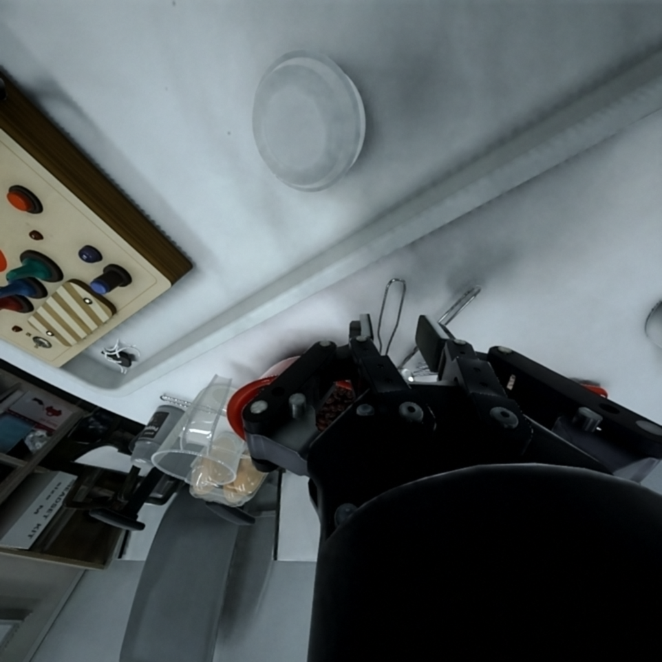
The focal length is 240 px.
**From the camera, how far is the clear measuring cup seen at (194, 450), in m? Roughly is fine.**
roughly 0.22 metres

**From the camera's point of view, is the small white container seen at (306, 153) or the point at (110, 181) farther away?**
the point at (110, 181)

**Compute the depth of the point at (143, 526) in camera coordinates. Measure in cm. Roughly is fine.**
roughly 110 centimetres

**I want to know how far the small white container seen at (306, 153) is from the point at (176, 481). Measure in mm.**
roughly 1792 millimetres

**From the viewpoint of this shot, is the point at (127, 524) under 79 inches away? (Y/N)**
Y

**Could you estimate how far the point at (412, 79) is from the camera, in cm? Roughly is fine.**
roughly 11 centimetres

